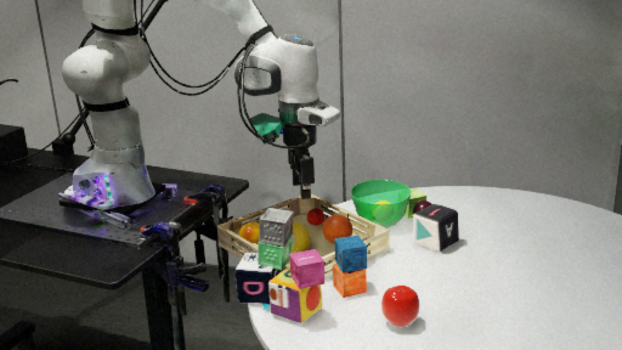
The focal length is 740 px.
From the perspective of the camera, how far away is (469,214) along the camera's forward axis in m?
1.89

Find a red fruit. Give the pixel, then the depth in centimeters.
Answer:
(395, 309), 140.4 centimeters

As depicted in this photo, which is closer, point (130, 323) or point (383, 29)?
point (383, 29)

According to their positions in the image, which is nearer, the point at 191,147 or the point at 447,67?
the point at 447,67

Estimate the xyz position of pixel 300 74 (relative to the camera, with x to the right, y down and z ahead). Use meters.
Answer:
(-0.021, -0.208, 1.529)

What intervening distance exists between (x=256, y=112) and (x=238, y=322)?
0.80m

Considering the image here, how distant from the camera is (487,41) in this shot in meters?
2.53

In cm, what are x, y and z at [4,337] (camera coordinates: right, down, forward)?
(-106.1, 56.1, 255.4)

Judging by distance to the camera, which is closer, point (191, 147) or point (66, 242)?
point (66, 242)

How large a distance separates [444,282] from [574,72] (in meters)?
1.24

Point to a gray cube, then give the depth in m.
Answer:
(282, 225), 1.471 m

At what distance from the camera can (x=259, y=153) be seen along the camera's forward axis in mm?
2914

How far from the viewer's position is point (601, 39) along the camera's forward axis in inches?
95.95

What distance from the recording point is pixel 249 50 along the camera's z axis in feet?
4.95

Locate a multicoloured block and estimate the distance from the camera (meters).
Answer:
[286, 304], 1.455 meters

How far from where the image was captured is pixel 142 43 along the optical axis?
5.769 ft

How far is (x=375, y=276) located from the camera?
162.0 cm

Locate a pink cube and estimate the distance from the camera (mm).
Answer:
[306, 274], 1420 mm

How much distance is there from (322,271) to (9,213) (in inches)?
34.74

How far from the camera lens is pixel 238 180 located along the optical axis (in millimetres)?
2032

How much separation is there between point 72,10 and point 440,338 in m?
2.12

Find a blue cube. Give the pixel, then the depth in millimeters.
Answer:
(357, 253), 1527 millimeters
